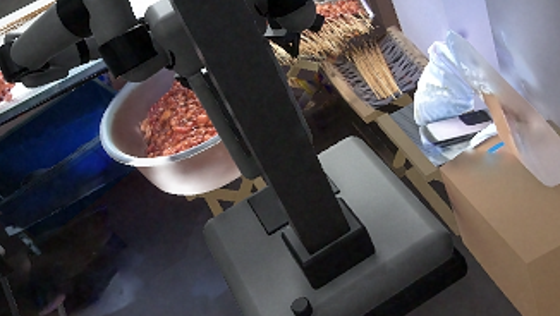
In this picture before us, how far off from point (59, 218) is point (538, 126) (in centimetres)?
153.2

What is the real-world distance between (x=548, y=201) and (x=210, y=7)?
75.4 cm

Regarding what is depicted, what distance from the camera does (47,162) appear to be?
260.3 cm

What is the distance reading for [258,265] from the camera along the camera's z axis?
167.9cm

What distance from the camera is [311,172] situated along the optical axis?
1409 mm

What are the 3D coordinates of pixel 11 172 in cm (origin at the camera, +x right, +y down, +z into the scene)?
(-89.8, 4.7, 254.5)

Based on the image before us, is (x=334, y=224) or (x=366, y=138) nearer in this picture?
(x=334, y=224)

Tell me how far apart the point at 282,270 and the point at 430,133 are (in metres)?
0.468

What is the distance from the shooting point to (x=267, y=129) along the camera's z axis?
1.317 meters

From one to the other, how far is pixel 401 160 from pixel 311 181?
62.0 cm

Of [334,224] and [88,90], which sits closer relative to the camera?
[334,224]

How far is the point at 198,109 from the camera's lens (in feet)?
6.382

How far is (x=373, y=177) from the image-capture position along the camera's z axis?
5.717ft

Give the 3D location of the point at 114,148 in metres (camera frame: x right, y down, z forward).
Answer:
(-0.404, -0.024, 1.839)

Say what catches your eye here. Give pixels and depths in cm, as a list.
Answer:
- white phone [437,129]: 170.7 cm

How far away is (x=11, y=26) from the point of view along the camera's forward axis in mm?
2355

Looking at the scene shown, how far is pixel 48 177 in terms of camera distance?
2267 mm

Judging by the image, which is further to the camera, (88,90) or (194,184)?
(88,90)
